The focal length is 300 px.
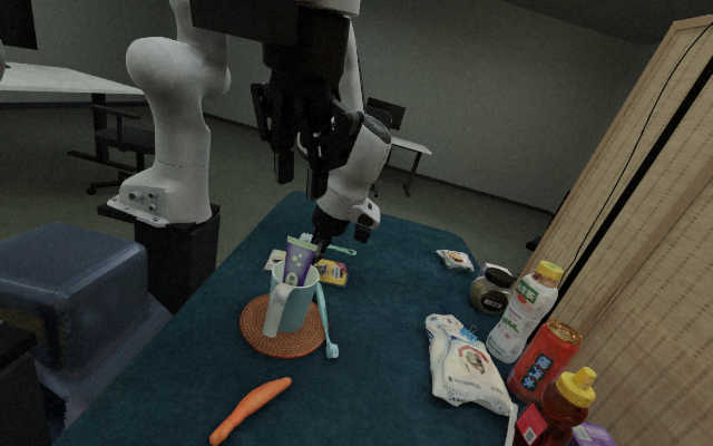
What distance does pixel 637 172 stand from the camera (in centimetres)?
80.0

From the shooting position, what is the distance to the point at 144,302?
658 millimetres

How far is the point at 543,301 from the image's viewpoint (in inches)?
20.99

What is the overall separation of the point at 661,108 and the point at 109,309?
180.5 centimetres

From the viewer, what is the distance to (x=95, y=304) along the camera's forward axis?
0.516 meters

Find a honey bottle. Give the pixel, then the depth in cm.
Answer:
(559, 420), 39.0 cm

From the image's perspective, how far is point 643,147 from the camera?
3.774 ft

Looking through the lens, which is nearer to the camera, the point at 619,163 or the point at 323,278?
the point at 323,278

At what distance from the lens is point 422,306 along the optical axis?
0.697m

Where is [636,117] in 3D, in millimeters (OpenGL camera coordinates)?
(1135, 427, -1201)

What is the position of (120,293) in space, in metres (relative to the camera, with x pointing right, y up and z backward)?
(-0.456, -0.137, -0.574)

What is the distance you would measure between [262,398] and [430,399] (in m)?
0.261

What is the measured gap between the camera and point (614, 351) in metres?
1.053

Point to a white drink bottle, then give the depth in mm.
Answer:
(535, 299), 537 mm

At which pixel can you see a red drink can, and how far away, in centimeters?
(545,359), 47.8 centimeters

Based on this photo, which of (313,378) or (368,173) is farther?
(368,173)

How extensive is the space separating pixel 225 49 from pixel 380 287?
24.91 inches

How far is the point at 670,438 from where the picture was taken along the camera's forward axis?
0.830m

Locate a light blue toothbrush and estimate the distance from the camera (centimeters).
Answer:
(334, 351), 48.7 centimeters

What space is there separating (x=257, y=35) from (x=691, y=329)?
1300mm

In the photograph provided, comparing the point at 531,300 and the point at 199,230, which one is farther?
the point at 199,230

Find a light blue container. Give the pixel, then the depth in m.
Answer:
[287,320], 0.492 m

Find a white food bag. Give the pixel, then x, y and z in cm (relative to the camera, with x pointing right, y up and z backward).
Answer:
[459, 375], at (16.5, -24.4, -47.6)
